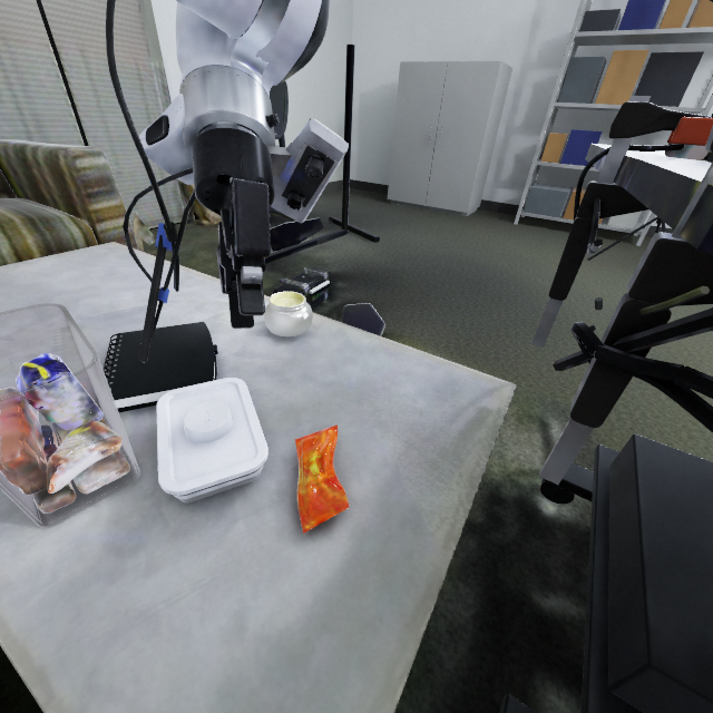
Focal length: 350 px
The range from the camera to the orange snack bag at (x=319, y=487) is 34.6 centimeters.
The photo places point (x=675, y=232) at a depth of 19.0 centimeters.
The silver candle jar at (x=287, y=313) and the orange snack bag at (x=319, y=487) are 33.2 centimeters apart.
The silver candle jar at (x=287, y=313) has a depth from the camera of 59.5 centimeters.
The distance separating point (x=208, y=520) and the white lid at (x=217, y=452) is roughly 6.4 centimeters.
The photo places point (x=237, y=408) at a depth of 42.1 centimeters.
